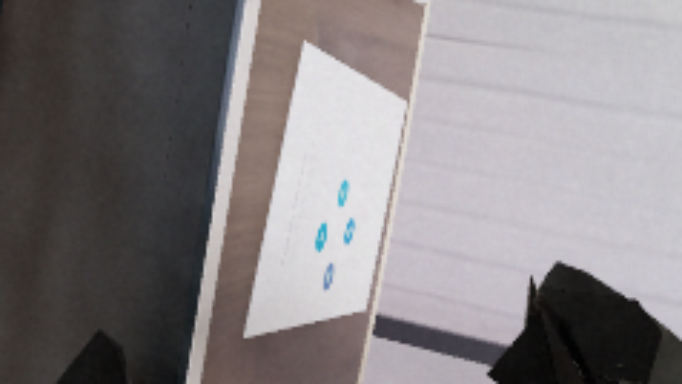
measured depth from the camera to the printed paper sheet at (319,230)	74.3 centimetres
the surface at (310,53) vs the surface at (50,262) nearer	the surface at (50,262)
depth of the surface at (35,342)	22.0 centimetres
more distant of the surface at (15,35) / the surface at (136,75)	the surface at (15,35)
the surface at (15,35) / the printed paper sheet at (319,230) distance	46.2 centimetres
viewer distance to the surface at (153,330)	14.5 centimetres
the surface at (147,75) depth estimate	16.1 centimetres
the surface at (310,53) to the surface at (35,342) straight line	45.5 centimetres
